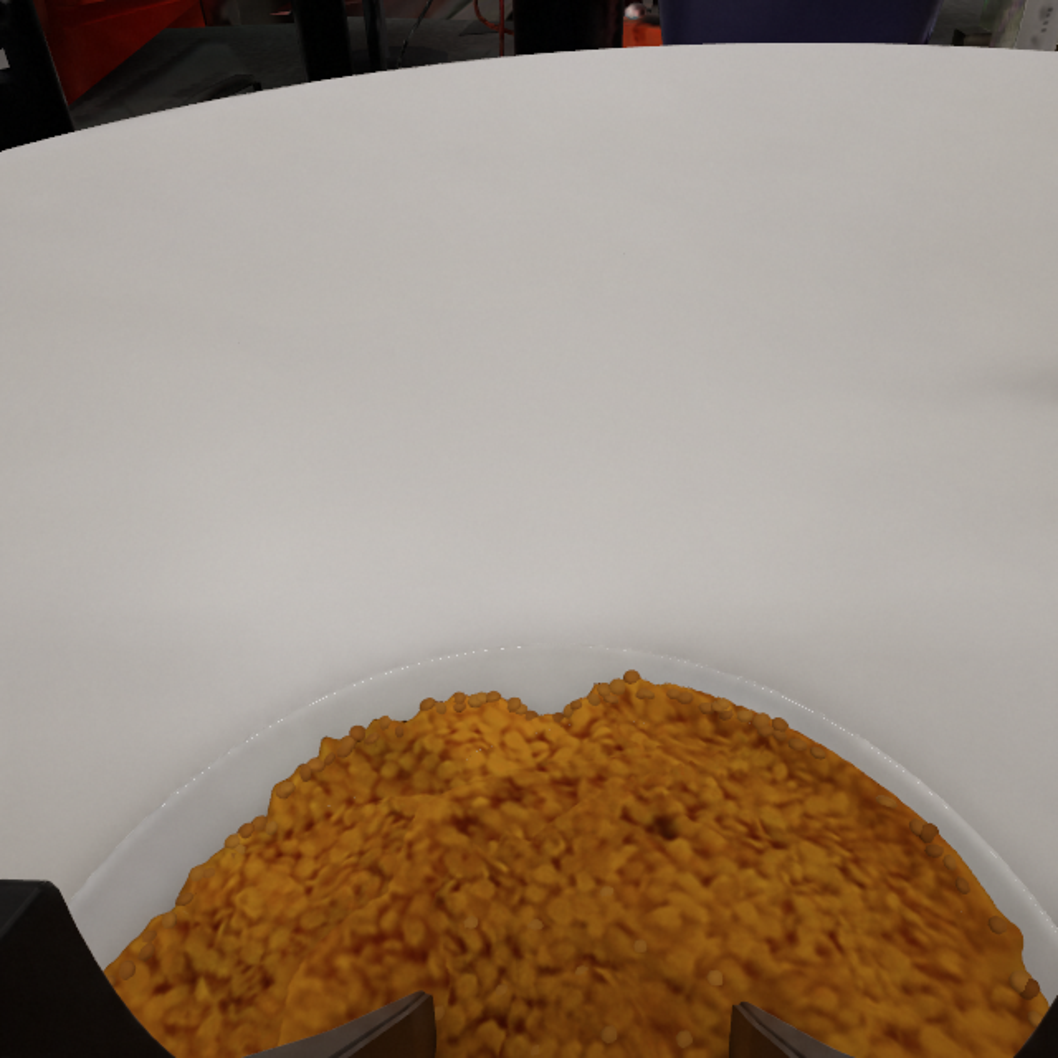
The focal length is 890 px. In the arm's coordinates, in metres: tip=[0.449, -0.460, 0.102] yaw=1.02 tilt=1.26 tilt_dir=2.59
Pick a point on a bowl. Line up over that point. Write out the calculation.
Bowl: at (220, 791)
Where the gripper would land: (581, 1035)
Gap right in the image ~ -0.076 m
Gap up in the image ~ 0.043 m
Image right, in the arm's axes = (cos(yaw), sin(yaw)) = (cos(1.02), sin(1.02)) = (0.523, 0.852)
Image up, in the arm's axes = (-sin(yaw), cos(yaw)) = (-0.852, 0.523)
Move = gap right * image right + gap up * image up = -0.076 * (0.523, 0.852) + 0.043 * (-0.852, 0.523) = (-0.076, -0.042) m
New position = tip + move = (0.449, -0.460) + (-0.076, -0.042) = (0.373, -0.502) m
Length of the move = sqrt((-0.076)**2 + (-0.042)**2) = 0.087 m
Lined up before the move (within 0.02 m)? 0.087 >= 0.02, so no
